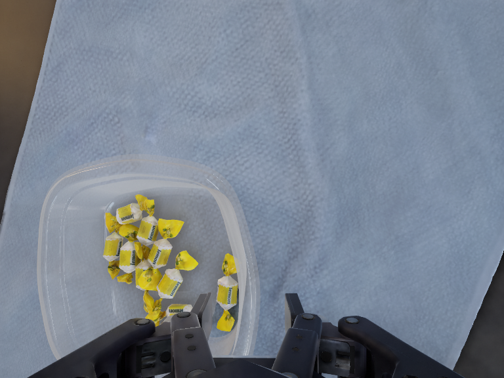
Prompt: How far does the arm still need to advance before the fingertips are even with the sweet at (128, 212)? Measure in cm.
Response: 8.6 centimetres

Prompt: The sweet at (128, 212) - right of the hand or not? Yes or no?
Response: no

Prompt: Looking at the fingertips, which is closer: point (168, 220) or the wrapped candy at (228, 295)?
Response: the wrapped candy at (228, 295)

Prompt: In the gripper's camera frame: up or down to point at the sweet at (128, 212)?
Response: up

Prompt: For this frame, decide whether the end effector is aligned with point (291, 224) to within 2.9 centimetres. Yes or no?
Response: no

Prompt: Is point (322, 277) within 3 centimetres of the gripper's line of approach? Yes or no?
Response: no

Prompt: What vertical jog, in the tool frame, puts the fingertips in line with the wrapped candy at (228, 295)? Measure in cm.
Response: 1.3 centimetres down

